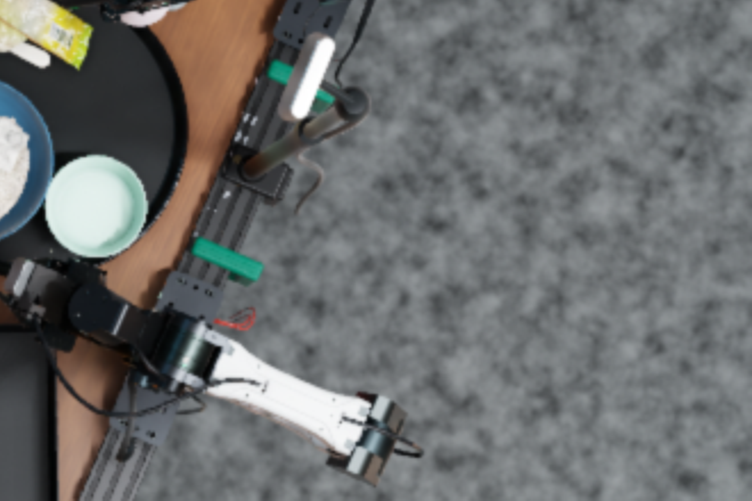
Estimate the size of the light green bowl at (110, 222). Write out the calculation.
Real size ≈ 12.1 cm
Edge pixels: (95, 154), (95, 257)
Size in the image = 257 - 154 = 103 px
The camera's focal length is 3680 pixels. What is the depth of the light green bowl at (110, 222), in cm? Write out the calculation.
Distance = focal length × real size / size in the image = 3680 × 12.1 / 103 = 432.3 cm
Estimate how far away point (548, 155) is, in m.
5.18
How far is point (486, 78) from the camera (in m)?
5.19
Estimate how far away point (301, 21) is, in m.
4.37
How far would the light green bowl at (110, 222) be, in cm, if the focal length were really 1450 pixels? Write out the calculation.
Distance = focal length × real size / size in the image = 1450 × 12.1 / 103 = 170.3 cm
